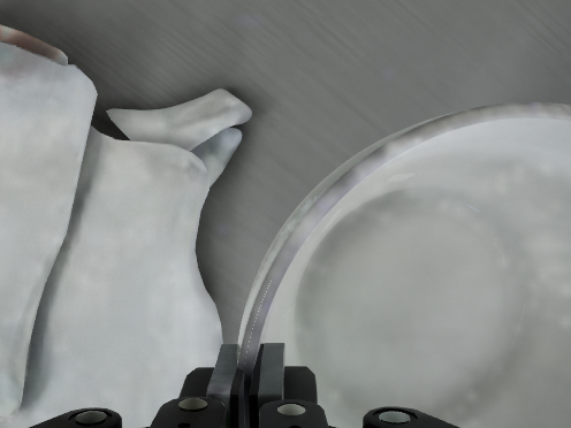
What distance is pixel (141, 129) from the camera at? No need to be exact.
About 13 inches.
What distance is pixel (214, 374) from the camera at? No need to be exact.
About 7 inches.
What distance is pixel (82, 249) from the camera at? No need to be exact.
About 12 inches.
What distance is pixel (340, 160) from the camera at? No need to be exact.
About 14 inches.
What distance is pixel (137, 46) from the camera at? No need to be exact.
About 13 inches.
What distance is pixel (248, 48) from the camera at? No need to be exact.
About 14 inches.
